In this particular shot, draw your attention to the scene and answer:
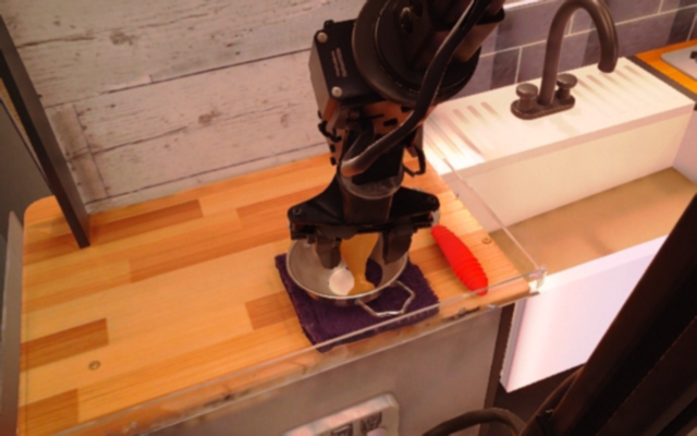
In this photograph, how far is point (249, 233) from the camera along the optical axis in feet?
1.827

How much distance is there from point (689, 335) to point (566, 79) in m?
0.616

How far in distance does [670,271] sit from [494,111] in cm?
60.4

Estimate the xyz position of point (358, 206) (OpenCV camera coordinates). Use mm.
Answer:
(6, -7, 375)

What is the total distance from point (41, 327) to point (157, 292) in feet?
0.300

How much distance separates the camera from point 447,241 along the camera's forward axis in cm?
51.7

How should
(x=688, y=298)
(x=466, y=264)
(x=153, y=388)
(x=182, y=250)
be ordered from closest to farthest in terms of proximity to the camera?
(x=688, y=298)
(x=153, y=388)
(x=466, y=264)
(x=182, y=250)

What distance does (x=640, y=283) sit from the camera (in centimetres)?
11.7

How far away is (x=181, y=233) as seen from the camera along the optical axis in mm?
561

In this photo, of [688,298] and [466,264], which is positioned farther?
[466,264]

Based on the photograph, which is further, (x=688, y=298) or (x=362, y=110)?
(x=362, y=110)

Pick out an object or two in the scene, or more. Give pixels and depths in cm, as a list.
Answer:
- spoon (462, 268): 49.6 cm

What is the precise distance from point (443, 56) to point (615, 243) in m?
0.572

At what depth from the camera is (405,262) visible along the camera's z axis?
18.26 inches

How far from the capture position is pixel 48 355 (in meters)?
0.466

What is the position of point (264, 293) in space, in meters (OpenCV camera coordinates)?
(-0.069, 0.062, 0.502)

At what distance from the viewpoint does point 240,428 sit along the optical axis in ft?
1.627

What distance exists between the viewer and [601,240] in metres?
0.668
